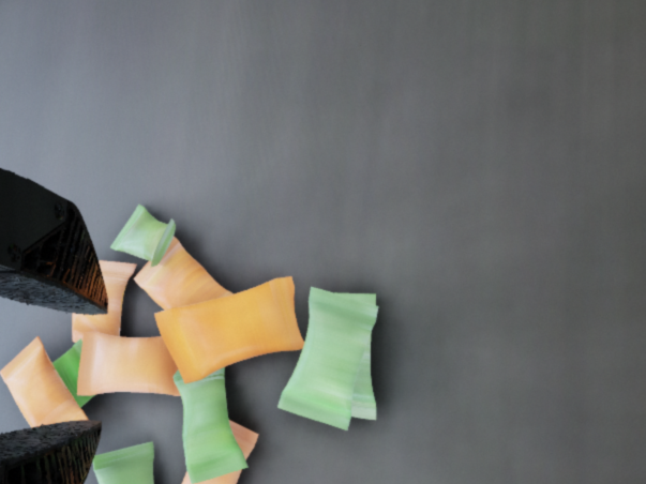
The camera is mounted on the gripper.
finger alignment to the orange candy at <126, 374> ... 0 mm to the right, 3 mm down
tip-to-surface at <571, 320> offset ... 170 mm to the right, 16 mm up, 15 mm forward
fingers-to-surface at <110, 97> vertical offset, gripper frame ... 133 mm up
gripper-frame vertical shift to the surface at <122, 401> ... 15 mm down
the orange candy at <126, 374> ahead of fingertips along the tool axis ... 29 mm
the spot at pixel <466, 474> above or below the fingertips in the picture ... below
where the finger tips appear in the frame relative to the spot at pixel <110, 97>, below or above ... below
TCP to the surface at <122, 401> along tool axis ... 45 mm
